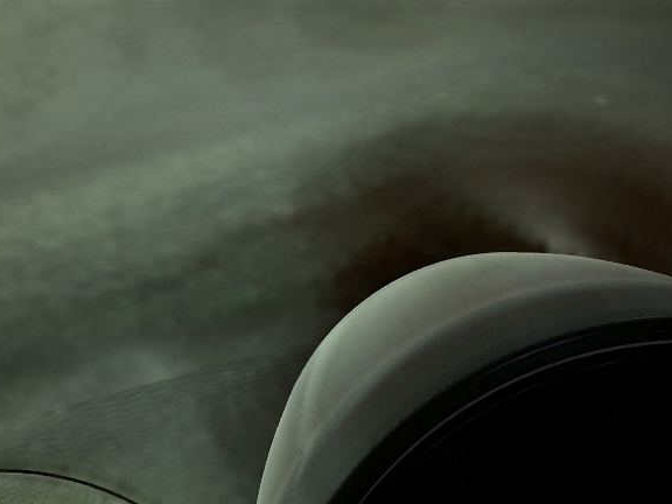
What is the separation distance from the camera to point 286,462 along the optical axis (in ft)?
0.407

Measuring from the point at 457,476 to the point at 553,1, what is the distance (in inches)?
4.31

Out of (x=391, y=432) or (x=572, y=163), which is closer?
(x=391, y=432)

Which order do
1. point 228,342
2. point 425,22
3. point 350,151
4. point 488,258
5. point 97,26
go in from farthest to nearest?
point 228,342 → point 350,151 → point 488,258 → point 425,22 → point 97,26

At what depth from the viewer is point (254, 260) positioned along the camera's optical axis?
19.7 cm

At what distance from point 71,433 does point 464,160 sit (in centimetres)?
9.8

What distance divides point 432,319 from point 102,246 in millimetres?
88

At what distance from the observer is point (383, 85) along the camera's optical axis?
0.159 metres

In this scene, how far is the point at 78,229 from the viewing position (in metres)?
0.184

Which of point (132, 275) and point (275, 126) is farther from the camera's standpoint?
point (132, 275)

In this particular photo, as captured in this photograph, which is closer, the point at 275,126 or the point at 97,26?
the point at 97,26

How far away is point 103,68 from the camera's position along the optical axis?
0.099 metres

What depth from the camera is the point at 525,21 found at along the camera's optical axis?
0.129 m

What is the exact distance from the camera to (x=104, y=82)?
0.347 feet

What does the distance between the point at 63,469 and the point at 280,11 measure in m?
0.137

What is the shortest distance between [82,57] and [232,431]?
12.3 centimetres

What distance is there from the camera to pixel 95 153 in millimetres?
154

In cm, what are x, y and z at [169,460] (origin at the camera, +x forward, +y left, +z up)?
(20.3, 3.4, -4.3)

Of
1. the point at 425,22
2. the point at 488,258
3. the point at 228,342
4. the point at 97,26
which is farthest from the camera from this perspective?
the point at 228,342

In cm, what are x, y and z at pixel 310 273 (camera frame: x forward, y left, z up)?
(20.0, 0.5, -0.4)

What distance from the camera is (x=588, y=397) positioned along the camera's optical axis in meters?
0.199

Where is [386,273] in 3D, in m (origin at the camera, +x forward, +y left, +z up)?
(0.202, -0.011, -0.004)

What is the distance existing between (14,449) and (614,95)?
0.450 feet
